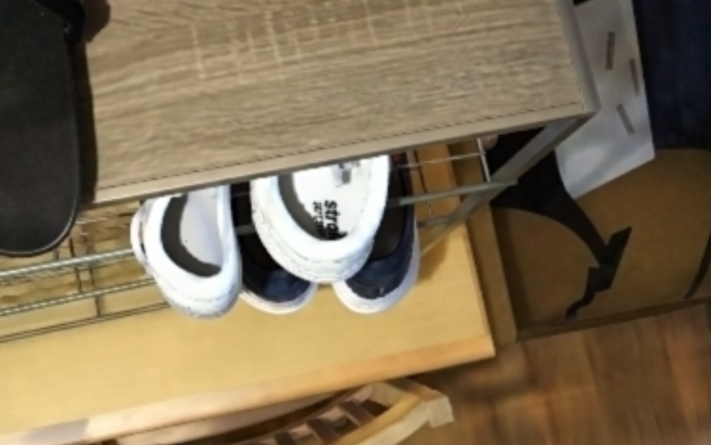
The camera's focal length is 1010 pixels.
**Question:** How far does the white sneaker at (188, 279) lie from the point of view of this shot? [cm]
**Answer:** 77

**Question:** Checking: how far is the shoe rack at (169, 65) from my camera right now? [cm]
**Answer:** 68

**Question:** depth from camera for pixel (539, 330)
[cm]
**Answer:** 185

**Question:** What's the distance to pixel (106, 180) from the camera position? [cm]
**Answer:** 65

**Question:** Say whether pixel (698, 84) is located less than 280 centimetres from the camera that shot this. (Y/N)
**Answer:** Y

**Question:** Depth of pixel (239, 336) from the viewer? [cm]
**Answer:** 128

